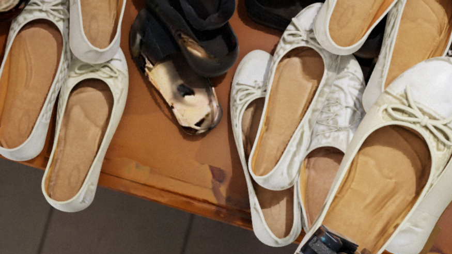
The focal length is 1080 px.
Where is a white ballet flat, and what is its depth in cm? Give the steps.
Location: (268, 163)
Endpoints: (267, 86), (323, 105)
Size in the image = sqrt((323 - 267)^2 + (105 - 86)^2) = 59 px
Actual size ≈ 7.2 cm
Distance from the camera = focal length * actual size / size in the image = 1080 * 7.2 / 59 = 131.8 cm
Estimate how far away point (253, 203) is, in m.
1.333
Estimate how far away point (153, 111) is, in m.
1.392
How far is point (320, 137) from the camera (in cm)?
133.7
